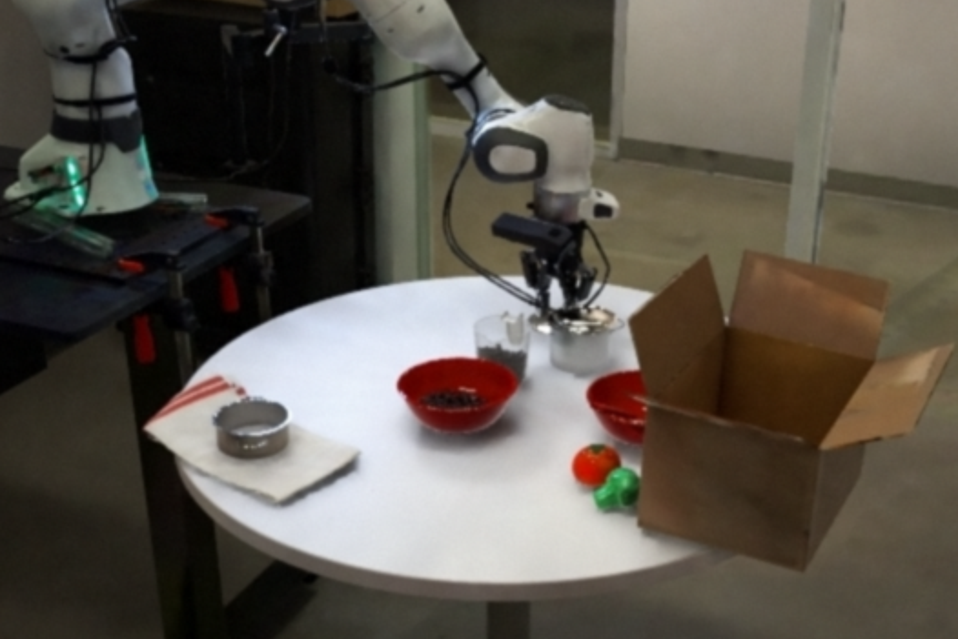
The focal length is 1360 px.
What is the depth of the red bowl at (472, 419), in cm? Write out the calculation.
Actual size ≈ 14.6 cm
Edge pixels: (400, 395), (511, 395)
Size in the image = 511 − 400 = 111 px
Distance from the camera = focal length × actual size / size in the image = 1360 × 14.6 / 111 = 178.9 cm
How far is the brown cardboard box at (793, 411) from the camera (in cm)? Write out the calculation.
Actual size ≈ 29.7 cm
Edge pixels: (639, 369), (889, 438)
Size in the image = √((889 − 639)² + (438 − 369)²) = 259 px
Distance from the camera = focal length × actual size / size in the image = 1360 × 29.7 / 259 = 156.0 cm
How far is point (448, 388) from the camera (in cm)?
191.1
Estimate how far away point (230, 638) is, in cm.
246.9
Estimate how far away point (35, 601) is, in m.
2.64
